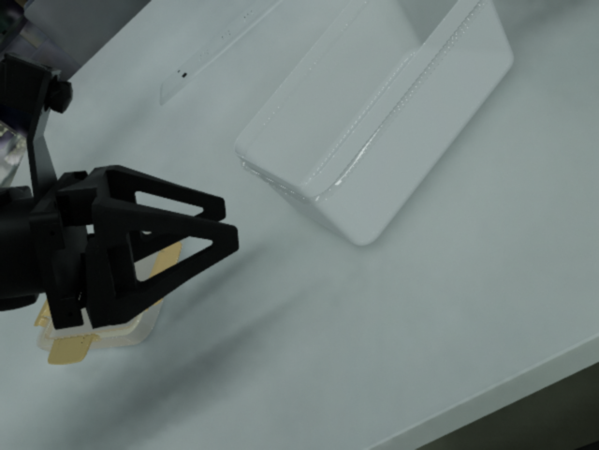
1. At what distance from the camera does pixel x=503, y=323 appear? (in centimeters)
Around 22.8 centimeters.
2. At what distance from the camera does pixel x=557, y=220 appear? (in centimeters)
Around 23.9 centimeters.
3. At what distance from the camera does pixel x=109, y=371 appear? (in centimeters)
Around 40.5 centimeters.
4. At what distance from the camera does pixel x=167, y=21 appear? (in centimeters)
Around 96.2 centimeters.
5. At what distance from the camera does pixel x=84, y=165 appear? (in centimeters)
Around 76.5 centimeters.
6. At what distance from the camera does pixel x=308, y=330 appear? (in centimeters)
Around 29.8 centimeters.
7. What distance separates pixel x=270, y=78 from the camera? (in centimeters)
Around 52.9 centimeters.
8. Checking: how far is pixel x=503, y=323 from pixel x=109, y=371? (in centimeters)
Around 32.2 centimeters.
